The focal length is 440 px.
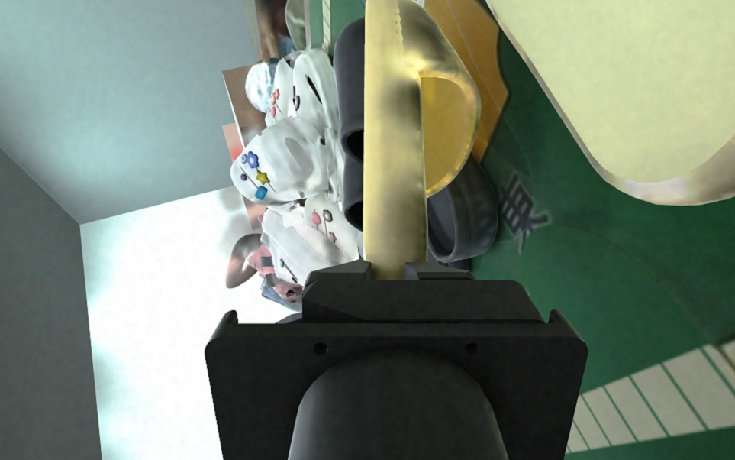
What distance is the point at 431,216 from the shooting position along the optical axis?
45.8 cm

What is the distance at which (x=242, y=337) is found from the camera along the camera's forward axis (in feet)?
0.377

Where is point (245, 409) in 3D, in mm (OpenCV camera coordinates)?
(-34, 51, 124)

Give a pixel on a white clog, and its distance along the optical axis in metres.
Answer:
[261,173], 0.727 metres

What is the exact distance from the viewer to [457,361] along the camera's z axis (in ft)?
0.385

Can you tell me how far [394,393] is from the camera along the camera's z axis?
4.00 inches

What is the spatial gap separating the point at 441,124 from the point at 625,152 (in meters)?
0.191

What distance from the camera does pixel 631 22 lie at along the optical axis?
130 millimetres

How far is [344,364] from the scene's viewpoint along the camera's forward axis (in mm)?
116

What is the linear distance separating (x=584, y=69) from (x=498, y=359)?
0.352 ft

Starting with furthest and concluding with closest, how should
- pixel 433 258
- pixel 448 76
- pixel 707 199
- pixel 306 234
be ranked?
pixel 306 234
pixel 433 258
pixel 448 76
pixel 707 199

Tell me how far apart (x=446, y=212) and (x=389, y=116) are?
9.21 inches

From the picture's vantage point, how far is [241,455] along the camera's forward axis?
0.431 feet

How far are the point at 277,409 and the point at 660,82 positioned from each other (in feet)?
0.463

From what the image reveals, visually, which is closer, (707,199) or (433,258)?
(707,199)

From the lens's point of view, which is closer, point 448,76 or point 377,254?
point 377,254

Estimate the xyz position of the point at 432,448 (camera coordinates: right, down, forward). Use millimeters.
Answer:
(13, 44, 88)

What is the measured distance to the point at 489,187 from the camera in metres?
0.377
